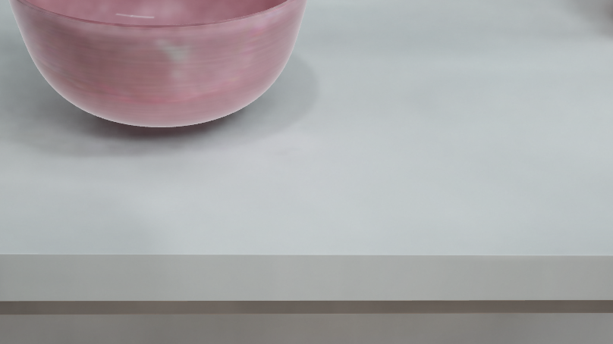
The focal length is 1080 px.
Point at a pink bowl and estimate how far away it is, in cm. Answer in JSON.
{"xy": [155, 10], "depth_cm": 60.9}
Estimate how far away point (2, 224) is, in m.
0.466
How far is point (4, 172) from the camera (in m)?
0.503
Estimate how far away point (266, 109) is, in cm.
57.3
